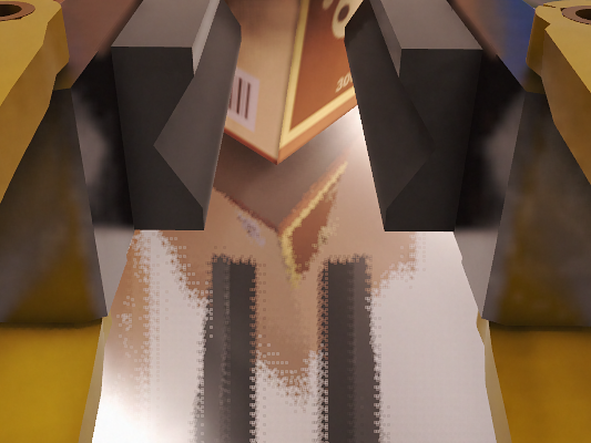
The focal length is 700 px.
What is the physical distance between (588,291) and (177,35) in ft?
0.146

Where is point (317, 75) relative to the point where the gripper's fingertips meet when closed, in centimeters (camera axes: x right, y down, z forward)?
(0.5, 1.2, 1.6)

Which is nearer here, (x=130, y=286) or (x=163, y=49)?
(x=163, y=49)

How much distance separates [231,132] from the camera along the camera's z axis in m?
0.152

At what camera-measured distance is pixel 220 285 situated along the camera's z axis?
14.5 cm

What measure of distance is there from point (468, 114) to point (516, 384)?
26mm

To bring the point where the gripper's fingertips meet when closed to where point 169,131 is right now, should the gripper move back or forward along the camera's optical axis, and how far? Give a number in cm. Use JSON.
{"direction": "back", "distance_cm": 5.1}

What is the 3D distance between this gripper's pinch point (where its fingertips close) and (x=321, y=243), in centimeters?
5.4

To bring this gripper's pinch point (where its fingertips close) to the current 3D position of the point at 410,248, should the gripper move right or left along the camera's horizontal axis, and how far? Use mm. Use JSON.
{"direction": "right", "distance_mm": 25}

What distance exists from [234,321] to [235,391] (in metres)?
0.015

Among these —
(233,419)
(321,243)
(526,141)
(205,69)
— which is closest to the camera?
(526,141)

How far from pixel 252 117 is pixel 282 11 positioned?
0.027 metres

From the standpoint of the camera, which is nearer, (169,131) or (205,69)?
(169,131)

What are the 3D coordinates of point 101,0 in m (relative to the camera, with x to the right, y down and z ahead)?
(-0.021, -0.024, 0.075)

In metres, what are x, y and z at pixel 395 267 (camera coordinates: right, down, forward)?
(0.021, 0.010, 0.149)

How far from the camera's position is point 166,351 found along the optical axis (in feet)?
0.448

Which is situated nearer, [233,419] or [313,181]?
[233,419]

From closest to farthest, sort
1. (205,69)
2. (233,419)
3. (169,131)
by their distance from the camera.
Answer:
1. (169,131)
2. (205,69)
3. (233,419)

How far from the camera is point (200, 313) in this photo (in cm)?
14.1

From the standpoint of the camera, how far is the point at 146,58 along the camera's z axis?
0.065 metres

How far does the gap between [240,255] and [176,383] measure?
3.1 centimetres

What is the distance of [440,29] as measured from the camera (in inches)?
2.75

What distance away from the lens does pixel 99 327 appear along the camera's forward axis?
6.3cm

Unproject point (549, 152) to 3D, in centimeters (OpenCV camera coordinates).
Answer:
(2.0, -0.5, 5.4)

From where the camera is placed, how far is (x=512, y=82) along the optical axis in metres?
0.056

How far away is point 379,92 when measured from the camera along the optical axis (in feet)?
0.308
